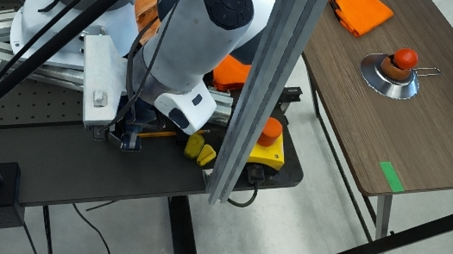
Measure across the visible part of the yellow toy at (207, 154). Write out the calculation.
Physical size ≈ 3.8 cm
Opposite edges: (202, 166), (211, 147)
Size in the image = sqrt((211 - 202)^2 + (166 - 147)^2) = 21 px
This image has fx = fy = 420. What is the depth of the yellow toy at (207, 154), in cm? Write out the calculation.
Depth = focal length * physical size / size in the image = 420 * 3.8 / 21 = 76.0 cm
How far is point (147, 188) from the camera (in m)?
0.667
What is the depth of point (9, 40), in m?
0.805
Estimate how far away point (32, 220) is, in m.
1.331
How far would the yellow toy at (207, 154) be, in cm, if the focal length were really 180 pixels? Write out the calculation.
Depth = focal length * physical size / size in the image = 180 * 3.8 / 21 = 32.6 cm
